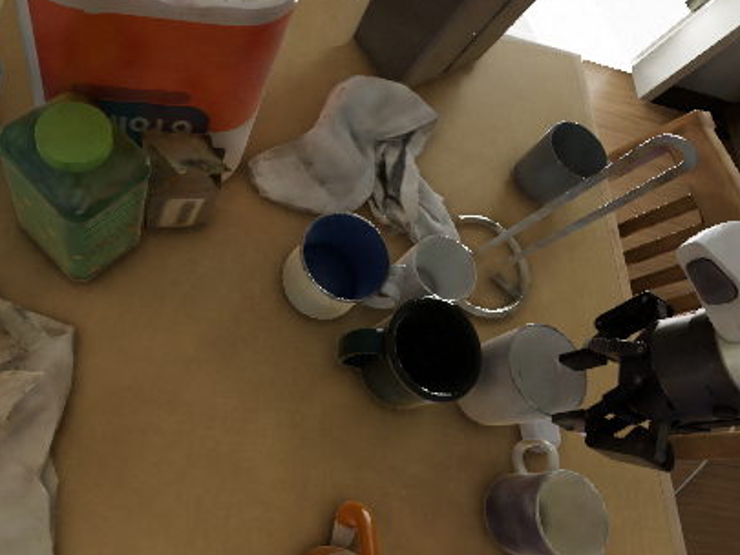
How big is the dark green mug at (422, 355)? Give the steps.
Real size ≈ 12.9 cm
Edges: (365, 385), (474, 328)
Size in pixels = √((474 − 365)² + (385 − 328)²) = 123 px
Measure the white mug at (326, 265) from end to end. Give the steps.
Real size ≈ 11.5 cm
Edges: (283, 273), (388, 255)
Size in pixels = √((388 − 283)² + (273 − 255)²) = 107 px
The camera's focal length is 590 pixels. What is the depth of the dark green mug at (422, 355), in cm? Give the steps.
Distance from the camera = focal length × real size / size in pixels = 590 × 12.9 / 123 = 61.9 cm
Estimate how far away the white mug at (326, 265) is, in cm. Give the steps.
Distance from the camera = focal length × real size / size in pixels = 590 × 11.5 / 107 = 63.4 cm
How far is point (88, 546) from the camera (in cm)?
50.4
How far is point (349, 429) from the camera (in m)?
0.612
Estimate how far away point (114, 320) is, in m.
0.590
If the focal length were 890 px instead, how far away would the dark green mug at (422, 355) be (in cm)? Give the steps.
Distance from the camera = focal length × real size / size in pixels = 890 × 12.9 / 123 = 93.3 cm
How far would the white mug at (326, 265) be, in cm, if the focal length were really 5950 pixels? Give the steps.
Distance from the camera = focal length × real size / size in pixels = 5950 × 11.5 / 107 = 639.5 cm
